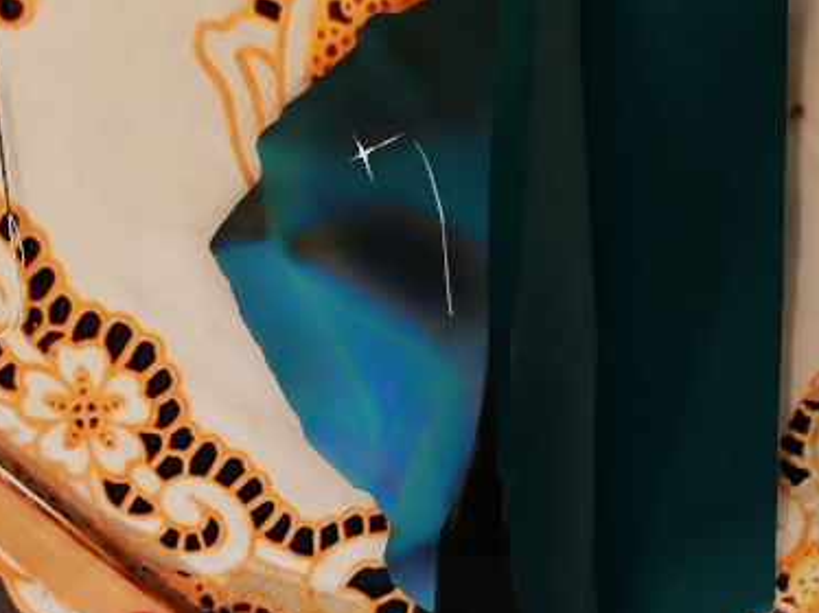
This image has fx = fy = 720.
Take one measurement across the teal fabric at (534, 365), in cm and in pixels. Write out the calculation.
Real size ≈ 13.4 cm
Edge pixels: (265, 360), (779, 370)
Apparent size = √((779 − 265)² + (370 − 360)²) = 514 px
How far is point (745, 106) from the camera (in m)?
0.162
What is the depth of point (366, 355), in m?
0.188
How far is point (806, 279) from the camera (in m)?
0.193
